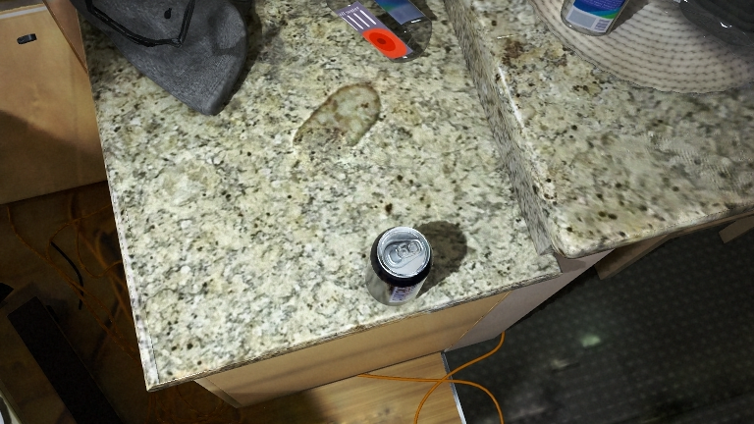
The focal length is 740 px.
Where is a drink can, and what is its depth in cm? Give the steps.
Pixel: (396, 247)
Edges: (370, 252), (424, 279)
Span in the image = sqrt((424 - 370)**2 + (279 - 252)**2) = 60 px
Actual span ~ 6.3 cm
Depth = focal length * actual span / span in the image = 740 * 6.3 / 60 = 77.7 cm
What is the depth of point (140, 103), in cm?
91.5
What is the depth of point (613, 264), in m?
1.688
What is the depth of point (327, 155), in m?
0.910
